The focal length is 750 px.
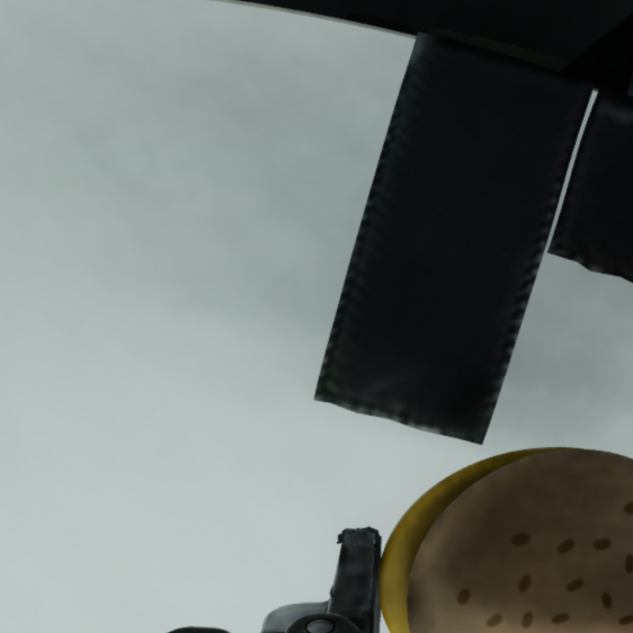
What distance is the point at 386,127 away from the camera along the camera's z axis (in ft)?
0.66

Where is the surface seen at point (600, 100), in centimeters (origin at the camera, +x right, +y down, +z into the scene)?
(7.6, -6.3, 19.3)

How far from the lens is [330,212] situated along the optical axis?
205 millimetres

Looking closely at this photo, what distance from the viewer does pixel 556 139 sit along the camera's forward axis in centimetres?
19.5

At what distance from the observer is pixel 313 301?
0.684 feet

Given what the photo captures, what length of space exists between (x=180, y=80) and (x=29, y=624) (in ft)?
0.60

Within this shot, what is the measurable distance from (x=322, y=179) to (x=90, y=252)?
2.75 inches

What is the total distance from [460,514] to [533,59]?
2.673 ft

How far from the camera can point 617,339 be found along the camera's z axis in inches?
7.92

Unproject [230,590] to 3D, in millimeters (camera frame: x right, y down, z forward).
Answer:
(-28, 85, 224)

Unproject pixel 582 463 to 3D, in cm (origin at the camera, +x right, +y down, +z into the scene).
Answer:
(4.8, 2.6, 12.7)

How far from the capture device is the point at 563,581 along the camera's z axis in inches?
4.63

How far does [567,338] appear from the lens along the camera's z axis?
203 millimetres

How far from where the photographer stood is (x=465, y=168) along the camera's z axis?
0.654ft

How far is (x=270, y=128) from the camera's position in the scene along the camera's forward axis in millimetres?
203
